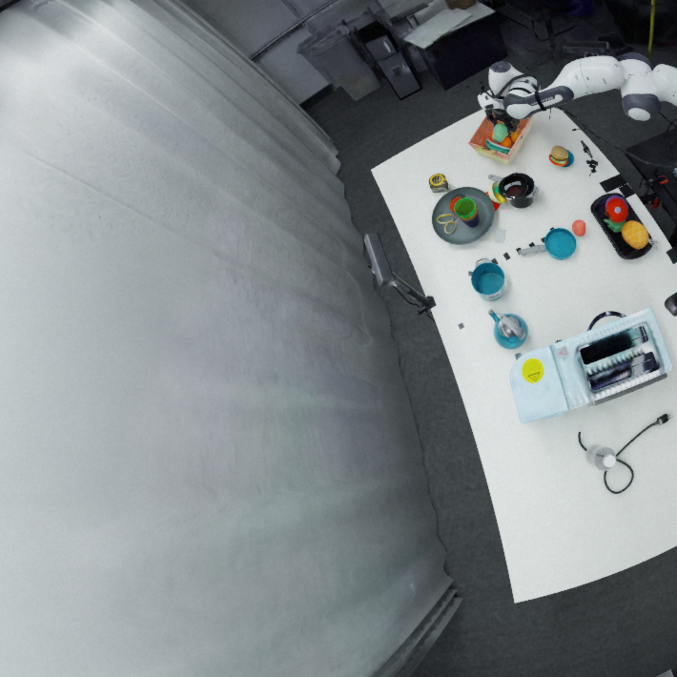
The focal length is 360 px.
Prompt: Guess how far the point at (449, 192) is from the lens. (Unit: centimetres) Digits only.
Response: 126

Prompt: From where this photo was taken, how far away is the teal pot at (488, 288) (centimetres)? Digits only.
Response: 114

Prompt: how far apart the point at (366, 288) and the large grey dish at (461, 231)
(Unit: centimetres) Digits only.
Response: 88

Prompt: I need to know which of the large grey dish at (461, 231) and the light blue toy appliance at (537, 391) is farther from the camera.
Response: large grey dish

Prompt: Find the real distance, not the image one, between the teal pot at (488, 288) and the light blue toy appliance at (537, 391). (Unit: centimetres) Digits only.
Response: 45

